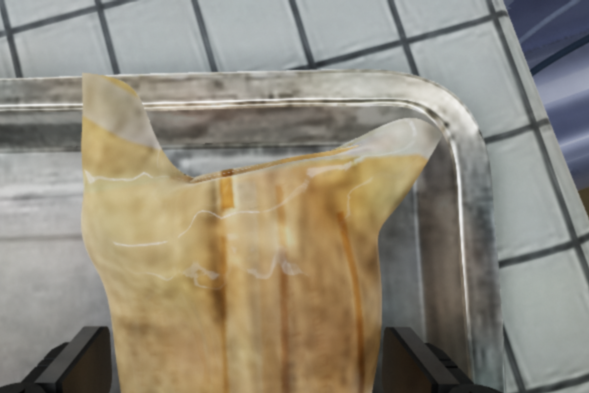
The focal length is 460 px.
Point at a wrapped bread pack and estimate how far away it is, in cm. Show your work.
Pixel: (286, 287)
Edge pixels: (86, 249), (381, 290)
Apparent span = sqrt((381 - 86)^2 + (290 - 249)^2) = 298 px
Real span ≈ 8.1 cm
Depth = focal length * real span / apparent span = 460 * 8.1 / 298 = 12.5 cm
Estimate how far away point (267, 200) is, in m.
0.11
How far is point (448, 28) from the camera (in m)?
0.19
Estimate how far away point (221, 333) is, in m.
0.12
